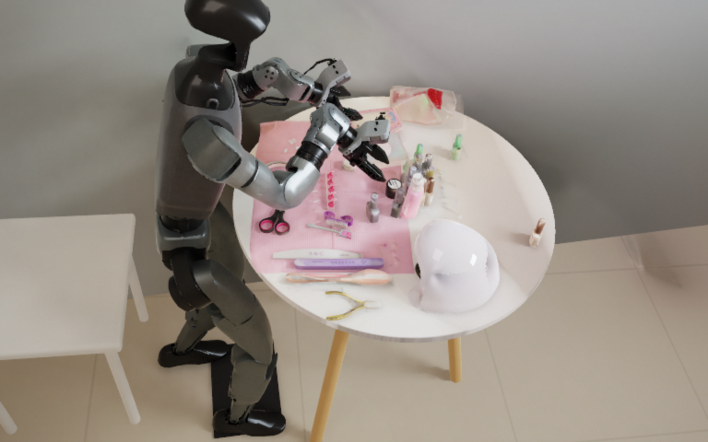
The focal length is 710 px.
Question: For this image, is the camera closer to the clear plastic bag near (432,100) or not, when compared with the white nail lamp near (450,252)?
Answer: no

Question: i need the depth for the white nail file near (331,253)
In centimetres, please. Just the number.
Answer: 146

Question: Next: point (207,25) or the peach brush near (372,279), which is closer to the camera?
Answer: point (207,25)

